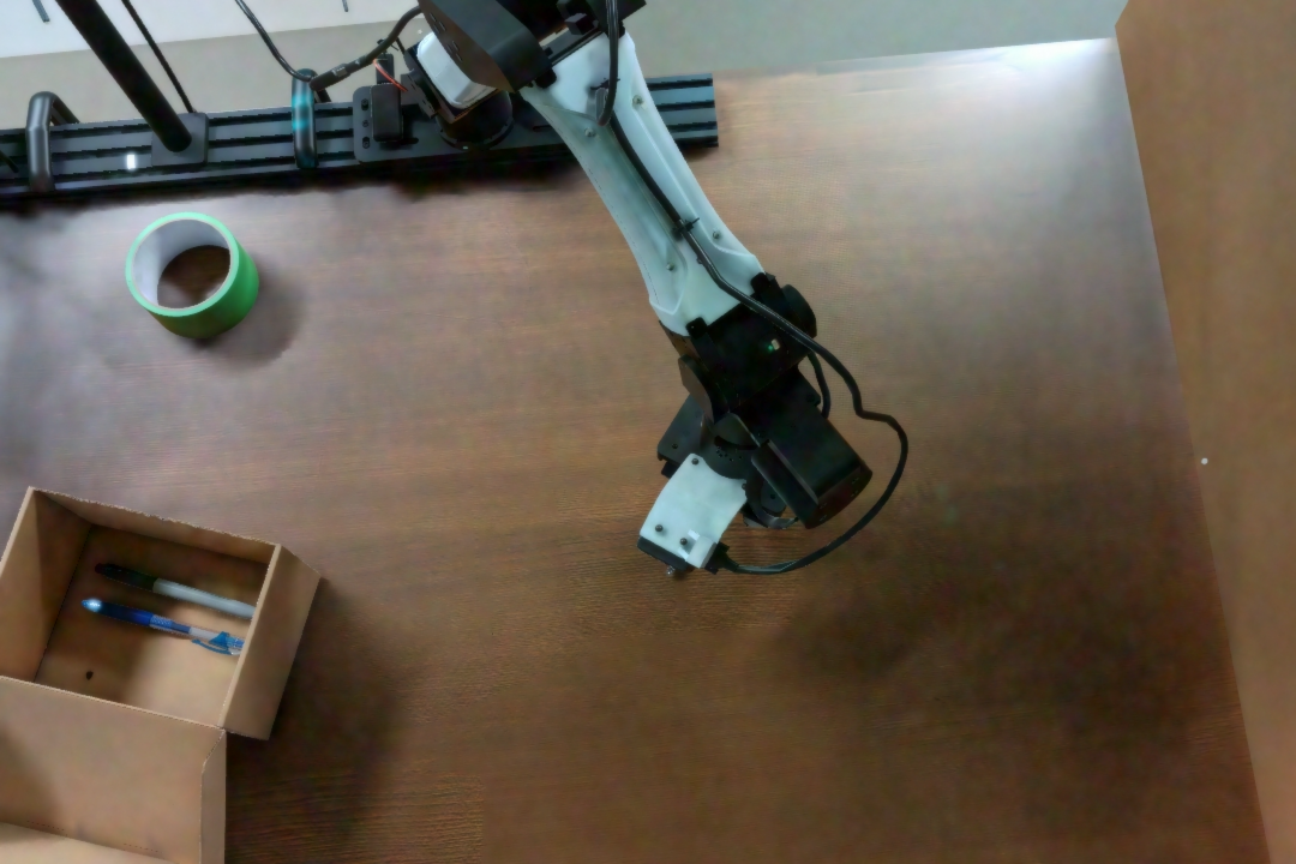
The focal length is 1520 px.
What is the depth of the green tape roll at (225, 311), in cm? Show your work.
True size ≈ 10.2 cm
Opposite edges: (145, 228), (239, 322)
Size in pixels = √((239 - 145)² + (322 - 228)²) = 133 px
Depth = focal length × true size / size in pixels = 1520 × 10.2 / 133 = 116.6 cm
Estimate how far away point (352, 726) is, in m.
1.145
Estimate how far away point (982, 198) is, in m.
1.278
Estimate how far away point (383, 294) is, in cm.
124.8
